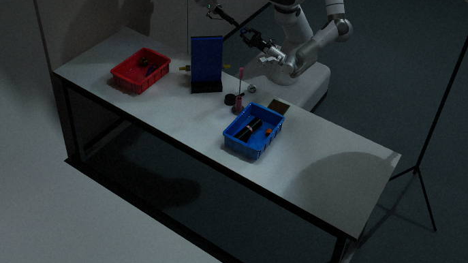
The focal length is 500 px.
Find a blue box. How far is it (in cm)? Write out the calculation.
Position in the image: (252, 149)
Opposite edges: (237, 117), (270, 143)
Size in pixels = √((270 − 237)² + (143 − 117)²) = 42 px
Real size ≈ 18.3 cm
Depth = focal length × real size ÷ size in pixels = 500 × 18.3 ÷ 42 = 217.9 cm
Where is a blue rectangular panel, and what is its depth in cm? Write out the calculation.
Position in the image: (201, 67)
Opposite edges: (190, 65), (222, 64)
Size in pixels = √((222 − 190)² + (65 − 64)²) = 32 px
Real size ≈ 14.6 cm
Depth = focal length × real size ÷ size in pixels = 500 × 14.6 ÷ 32 = 228.1 cm
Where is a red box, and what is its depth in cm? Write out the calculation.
Position in the image: (131, 80)
Opposite edges: (120, 85), (161, 54)
Size in pixels = √((161 − 120)² + (85 − 54)²) = 51 px
Real size ≈ 25.1 cm
Depth = focal length × real size ÷ size in pixels = 500 × 25.1 ÷ 51 = 246.1 cm
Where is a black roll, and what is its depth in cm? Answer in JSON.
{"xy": [253, 123], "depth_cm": 218.5}
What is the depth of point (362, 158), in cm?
214.0
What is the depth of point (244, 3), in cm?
391.1
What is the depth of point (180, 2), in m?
3.145
